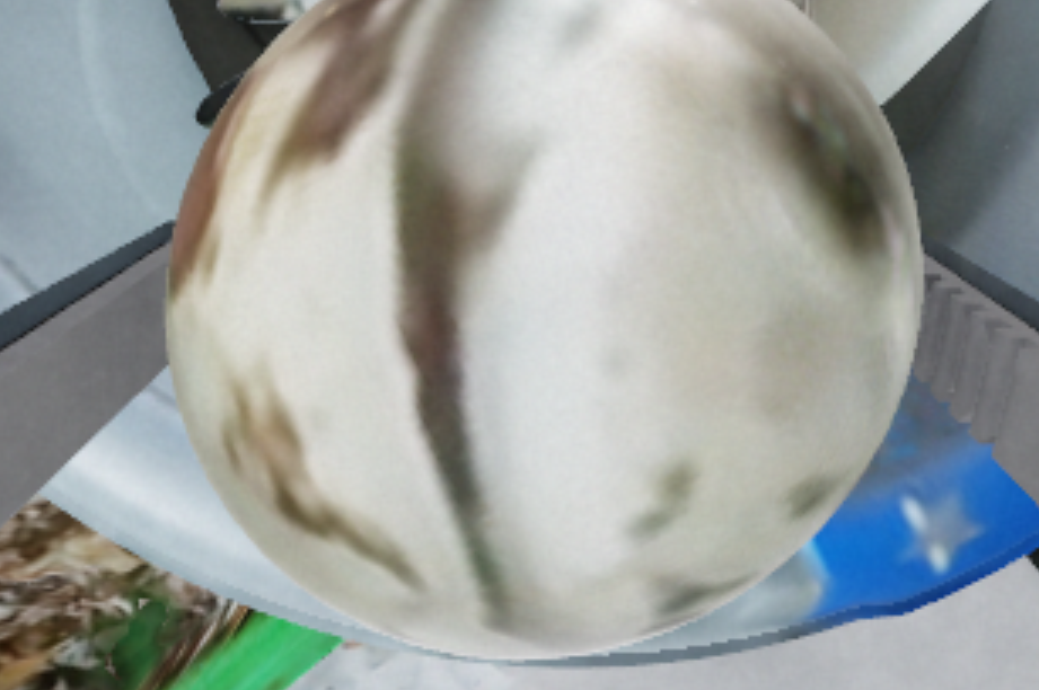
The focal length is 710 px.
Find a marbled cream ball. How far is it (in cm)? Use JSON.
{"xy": [502, 285], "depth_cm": 5.1}
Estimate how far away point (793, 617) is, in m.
0.15
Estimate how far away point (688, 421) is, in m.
0.05
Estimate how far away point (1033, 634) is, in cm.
31.0
